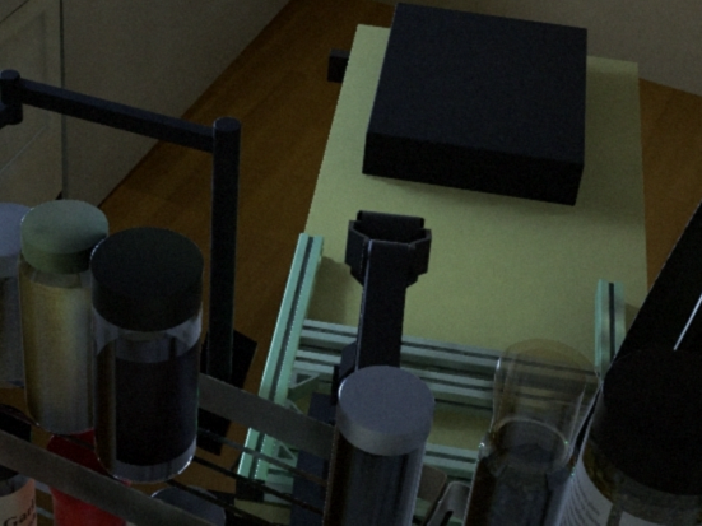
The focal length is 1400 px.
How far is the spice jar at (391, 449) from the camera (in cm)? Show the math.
Actual span ≈ 4.1 cm
Edge pixels: (334, 443), (424, 454)
Apparent span = sqrt((424 - 334)^2 + (454 - 443)^2) = 91 px
Distance from the camera = focal length * actual span / apparent span = 1400 * 4.1 / 91 = 63.1 cm
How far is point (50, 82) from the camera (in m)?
3.054
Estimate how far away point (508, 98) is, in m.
2.410
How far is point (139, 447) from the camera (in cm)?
67.7
